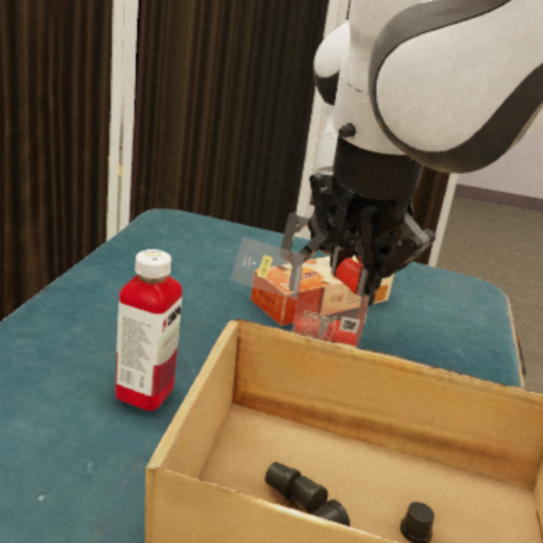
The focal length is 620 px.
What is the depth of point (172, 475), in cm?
50.3
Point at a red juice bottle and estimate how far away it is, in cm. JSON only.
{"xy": [157, 347], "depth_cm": 70.3}
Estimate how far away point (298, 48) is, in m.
1.639
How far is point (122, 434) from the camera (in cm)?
69.9
